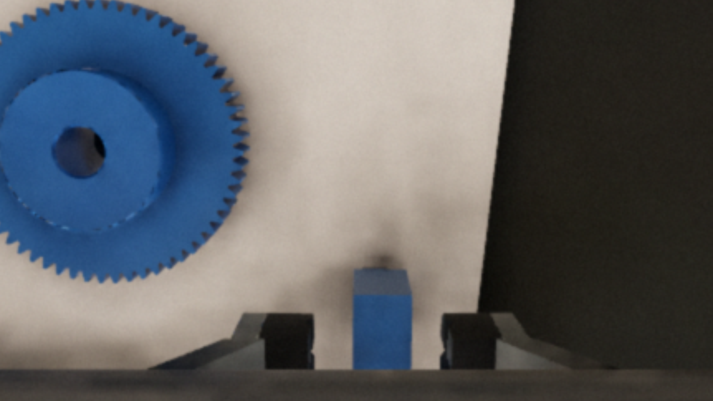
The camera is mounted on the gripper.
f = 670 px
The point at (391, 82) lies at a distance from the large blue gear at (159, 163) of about 5.4 centimetres.
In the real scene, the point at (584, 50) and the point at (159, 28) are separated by 9.7 centimetres, point to point.
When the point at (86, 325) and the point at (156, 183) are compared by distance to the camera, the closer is the point at (156, 183).
